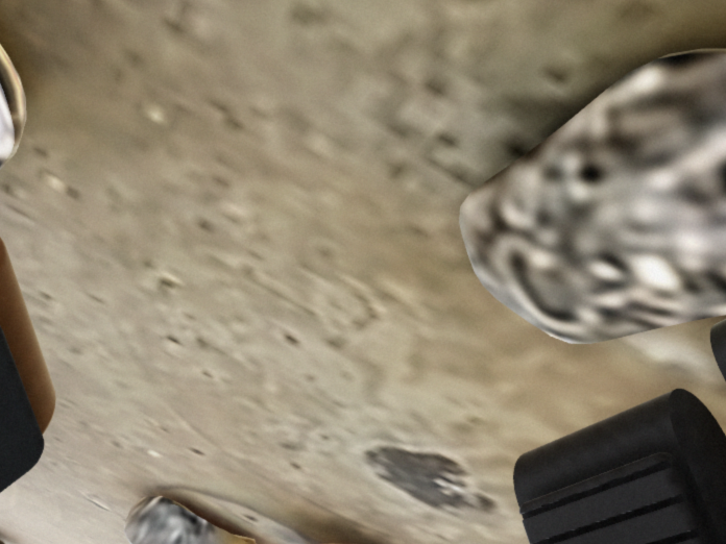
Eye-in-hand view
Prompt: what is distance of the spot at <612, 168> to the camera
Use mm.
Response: 77 mm.

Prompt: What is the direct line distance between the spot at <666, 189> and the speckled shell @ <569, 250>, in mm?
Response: 13 mm.

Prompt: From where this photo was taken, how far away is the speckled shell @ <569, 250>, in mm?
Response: 85 mm.

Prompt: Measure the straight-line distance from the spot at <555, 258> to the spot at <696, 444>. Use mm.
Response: 27 mm.

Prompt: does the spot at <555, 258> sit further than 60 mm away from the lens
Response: Yes.

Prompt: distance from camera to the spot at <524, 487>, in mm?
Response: 103 mm.

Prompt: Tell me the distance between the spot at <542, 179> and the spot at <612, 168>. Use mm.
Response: 8 mm.

